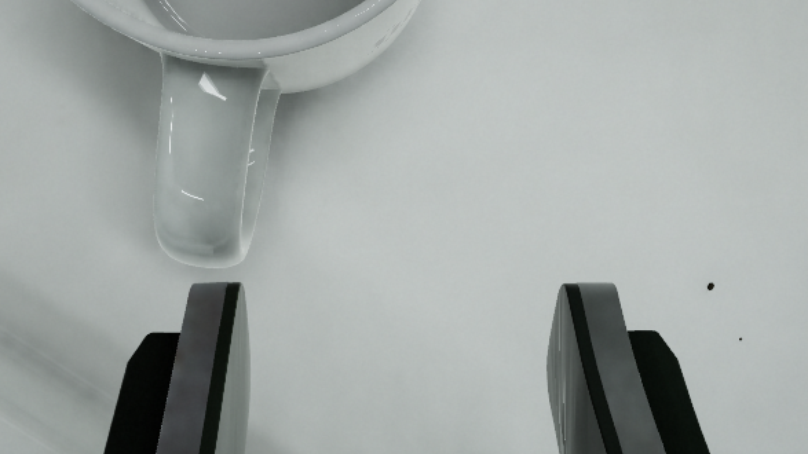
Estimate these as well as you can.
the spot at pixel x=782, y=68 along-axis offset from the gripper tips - 123 millimetres
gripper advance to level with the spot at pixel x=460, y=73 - 120 millimetres
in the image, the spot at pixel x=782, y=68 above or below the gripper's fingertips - Above
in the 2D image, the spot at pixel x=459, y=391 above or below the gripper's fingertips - Below
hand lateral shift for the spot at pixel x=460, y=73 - Right 19 millimetres
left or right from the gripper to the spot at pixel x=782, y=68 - Right
